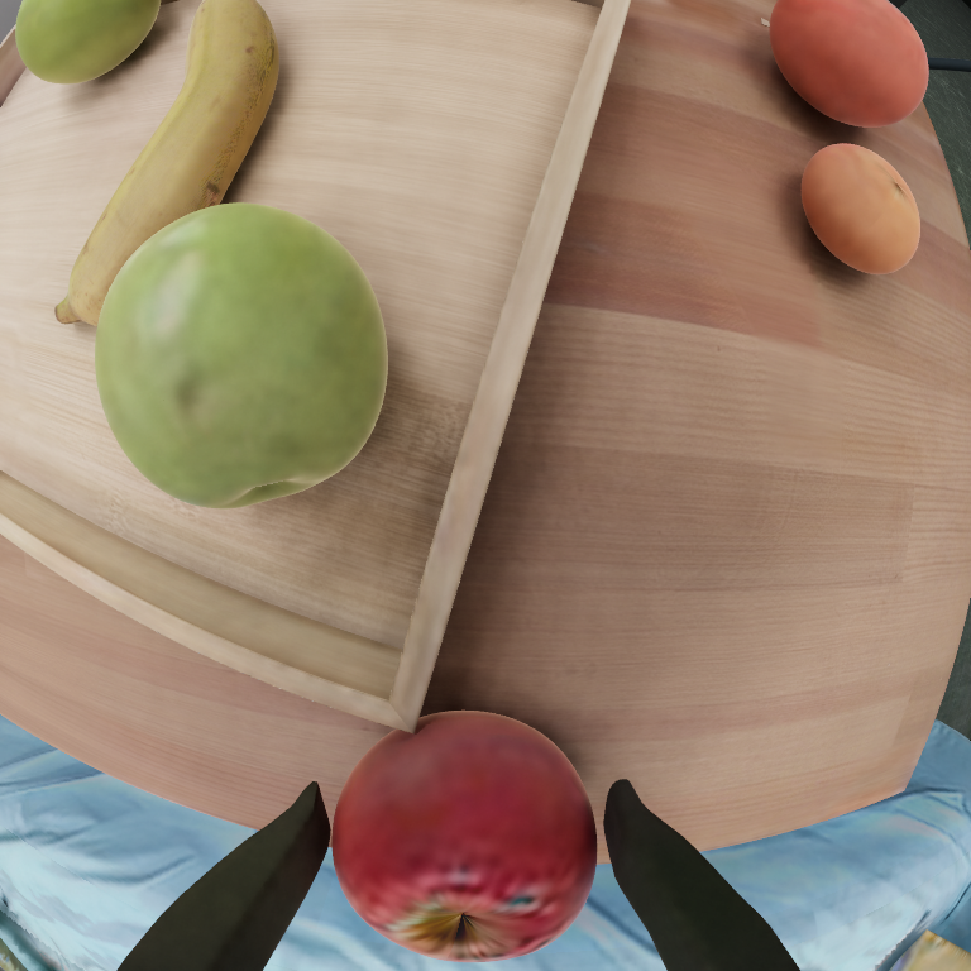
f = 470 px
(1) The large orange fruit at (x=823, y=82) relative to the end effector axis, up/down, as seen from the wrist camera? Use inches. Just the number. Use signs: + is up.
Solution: +10.1
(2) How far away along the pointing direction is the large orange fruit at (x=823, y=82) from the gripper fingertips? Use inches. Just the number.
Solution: 0.4
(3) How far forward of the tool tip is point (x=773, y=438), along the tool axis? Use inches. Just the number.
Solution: 1.5
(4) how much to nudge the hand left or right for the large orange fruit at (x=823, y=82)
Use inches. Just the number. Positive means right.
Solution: +5.5
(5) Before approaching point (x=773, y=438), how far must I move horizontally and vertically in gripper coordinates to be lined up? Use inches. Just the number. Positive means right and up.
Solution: +4.1, +4.3
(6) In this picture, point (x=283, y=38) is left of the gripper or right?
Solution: left
